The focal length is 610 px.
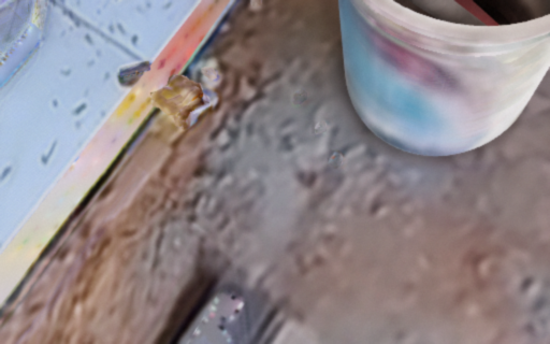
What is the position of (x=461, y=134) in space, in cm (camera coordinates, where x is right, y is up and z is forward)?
(14.9, 3.0, 48.7)

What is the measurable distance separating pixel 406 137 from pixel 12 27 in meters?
0.36

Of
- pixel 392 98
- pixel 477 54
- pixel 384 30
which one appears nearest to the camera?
pixel 477 54

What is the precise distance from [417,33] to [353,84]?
0.16 metres

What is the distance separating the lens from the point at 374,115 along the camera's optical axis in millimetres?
511

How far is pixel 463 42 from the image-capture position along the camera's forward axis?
33.5 cm

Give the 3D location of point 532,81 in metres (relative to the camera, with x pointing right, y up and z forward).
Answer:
(0.182, 0.064, 0.431)

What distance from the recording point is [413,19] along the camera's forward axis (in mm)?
337

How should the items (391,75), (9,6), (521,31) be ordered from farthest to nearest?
(9,6) → (391,75) → (521,31)

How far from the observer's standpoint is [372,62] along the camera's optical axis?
429 mm

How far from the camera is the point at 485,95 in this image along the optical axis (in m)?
0.41

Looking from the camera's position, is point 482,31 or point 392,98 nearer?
point 482,31

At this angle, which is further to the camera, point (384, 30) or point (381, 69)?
point (381, 69)

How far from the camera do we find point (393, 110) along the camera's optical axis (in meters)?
0.47

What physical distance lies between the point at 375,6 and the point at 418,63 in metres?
0.06

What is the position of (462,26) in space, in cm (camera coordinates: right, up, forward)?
(10.2, 7.9, 33.1)

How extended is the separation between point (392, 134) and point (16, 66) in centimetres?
35.0

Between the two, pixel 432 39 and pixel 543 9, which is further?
pixel 543 9

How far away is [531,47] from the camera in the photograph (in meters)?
0.36

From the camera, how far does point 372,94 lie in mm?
476

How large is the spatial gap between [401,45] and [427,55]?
1.7cm

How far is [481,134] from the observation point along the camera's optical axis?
500mm

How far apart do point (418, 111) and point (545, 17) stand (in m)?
0.14
